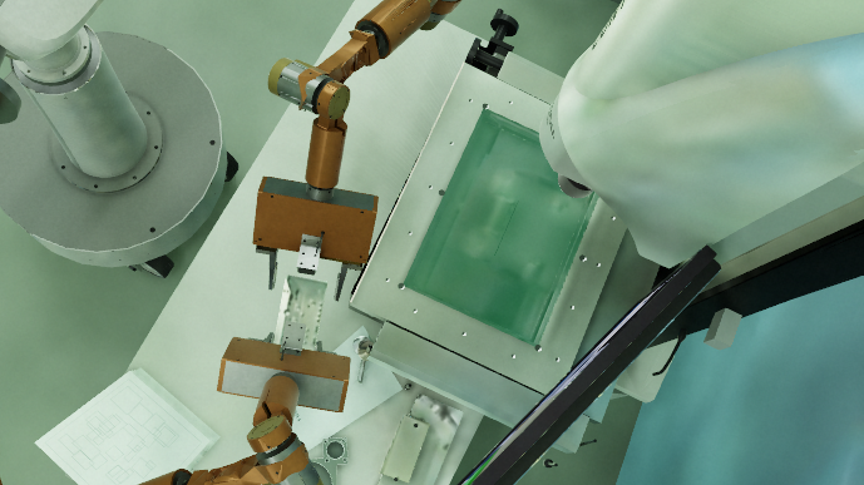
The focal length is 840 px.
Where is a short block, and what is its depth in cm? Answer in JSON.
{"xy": [404, 440], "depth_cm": 144.9}
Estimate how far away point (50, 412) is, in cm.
210.8
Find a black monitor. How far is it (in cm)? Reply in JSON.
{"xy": [578, 394], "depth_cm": 91.7}
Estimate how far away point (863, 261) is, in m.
0.890
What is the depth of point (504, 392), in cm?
127.0
